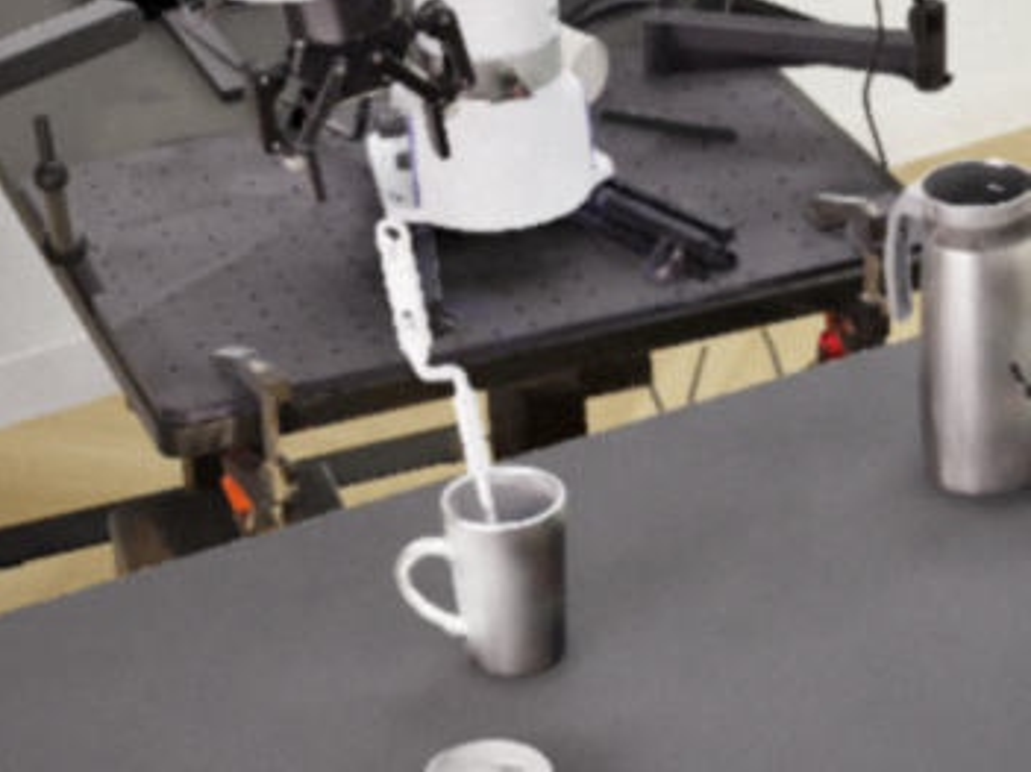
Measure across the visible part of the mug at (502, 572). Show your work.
Actual size ≈ 11.8 cm
Opposite edges: (394, 572), (566, 572)
Apparent size = 566 − 394 = 172 px
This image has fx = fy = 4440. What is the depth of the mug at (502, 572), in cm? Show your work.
Depth = focal length × actual size / apparent size = 4440 × 11.8 / 172 = 304.6 cm
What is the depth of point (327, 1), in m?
2.784
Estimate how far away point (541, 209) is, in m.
3.455
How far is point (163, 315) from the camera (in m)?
3.472
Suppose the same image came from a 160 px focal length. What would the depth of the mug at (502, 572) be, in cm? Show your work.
Depth = focal length × actual size / apparent size = 160 × 11.8 / 172 = 11.0 cm
